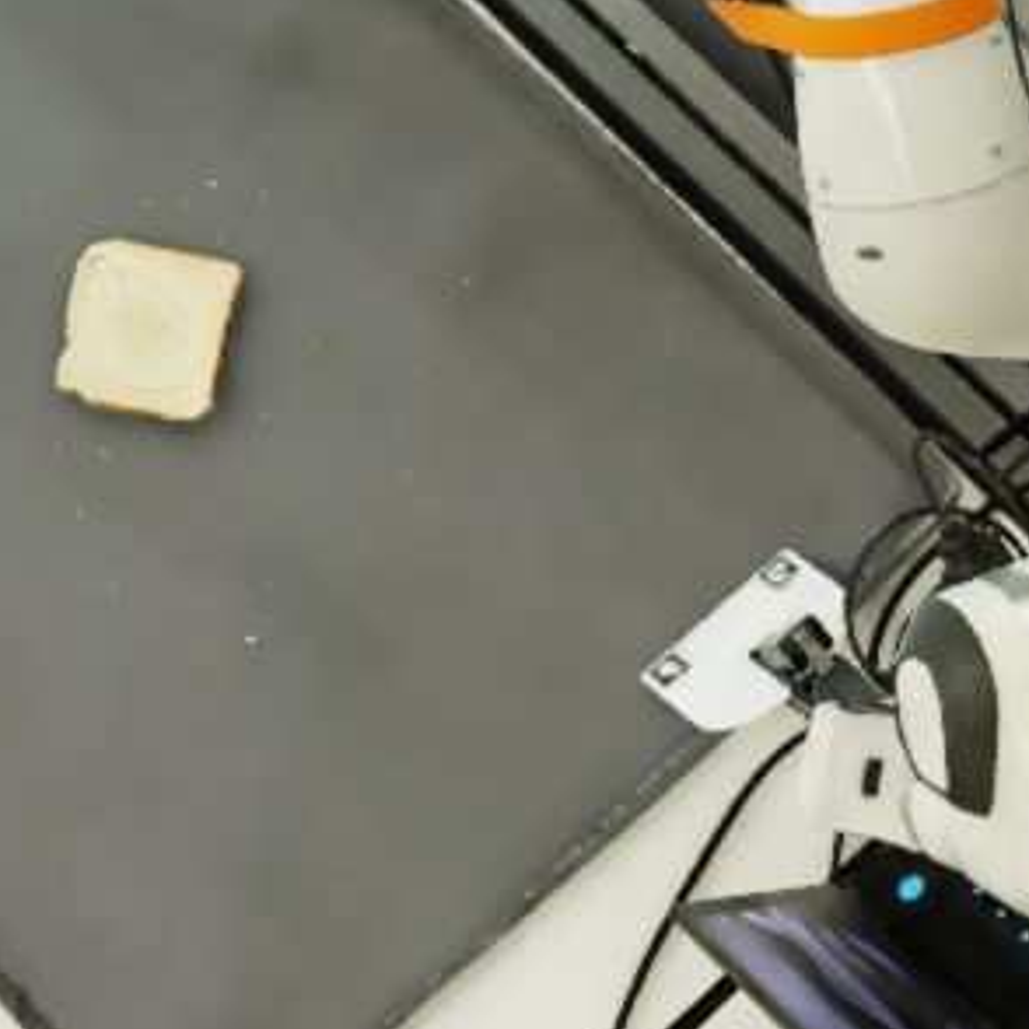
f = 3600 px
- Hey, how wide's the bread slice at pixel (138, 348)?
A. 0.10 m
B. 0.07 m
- B
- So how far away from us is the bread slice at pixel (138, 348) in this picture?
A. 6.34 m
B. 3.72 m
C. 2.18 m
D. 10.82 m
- C
